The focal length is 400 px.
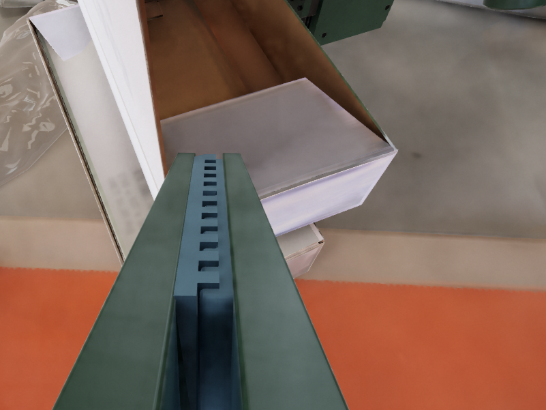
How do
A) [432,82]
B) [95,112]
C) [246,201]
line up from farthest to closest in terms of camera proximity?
1. [432,82]
2. [95,112]
3. [246,201]

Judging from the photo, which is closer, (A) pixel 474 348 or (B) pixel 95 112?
(B) pixel 95 112

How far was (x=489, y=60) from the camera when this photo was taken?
1.375 feet

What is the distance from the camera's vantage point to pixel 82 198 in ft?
0.92

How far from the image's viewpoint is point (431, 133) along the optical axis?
361mm

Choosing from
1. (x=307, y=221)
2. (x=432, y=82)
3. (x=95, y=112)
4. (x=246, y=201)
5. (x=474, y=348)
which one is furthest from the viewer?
(x=432, y=82)

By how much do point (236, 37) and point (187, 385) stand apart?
23.6cm

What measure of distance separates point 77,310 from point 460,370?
0.794 feet

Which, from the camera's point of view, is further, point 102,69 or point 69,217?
point 69,217

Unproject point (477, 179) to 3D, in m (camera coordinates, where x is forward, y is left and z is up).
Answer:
(0.342, -0.157, 0.019)

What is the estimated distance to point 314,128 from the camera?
162 mm

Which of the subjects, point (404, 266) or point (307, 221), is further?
point (404, 266)

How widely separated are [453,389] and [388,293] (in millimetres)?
66

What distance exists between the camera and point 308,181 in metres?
0.15

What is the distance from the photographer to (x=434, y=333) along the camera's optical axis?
271 mm

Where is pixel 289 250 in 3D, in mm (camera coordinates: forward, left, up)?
(186, -6, -21)

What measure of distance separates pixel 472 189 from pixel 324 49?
0.598 feet

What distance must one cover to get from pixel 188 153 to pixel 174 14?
0.20 meters

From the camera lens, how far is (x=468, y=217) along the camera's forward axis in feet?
1.06

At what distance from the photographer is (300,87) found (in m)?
0.17

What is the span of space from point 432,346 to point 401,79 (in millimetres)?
238

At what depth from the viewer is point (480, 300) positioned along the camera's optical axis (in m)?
0.29

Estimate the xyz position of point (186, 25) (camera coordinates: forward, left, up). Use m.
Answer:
(0.238, 0.052, 0.106)
